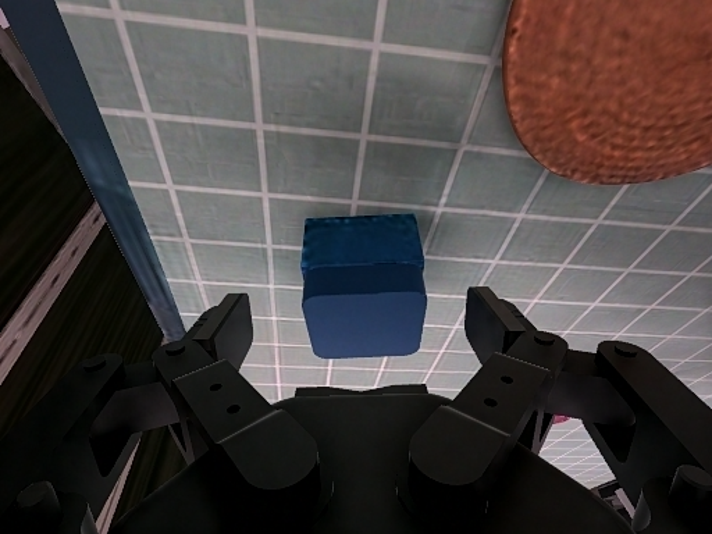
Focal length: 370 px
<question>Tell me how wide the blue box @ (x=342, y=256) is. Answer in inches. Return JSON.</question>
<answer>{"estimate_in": 2.3}</answer>
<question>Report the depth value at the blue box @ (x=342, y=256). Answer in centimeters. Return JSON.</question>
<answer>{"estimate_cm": 19.1}</answer>
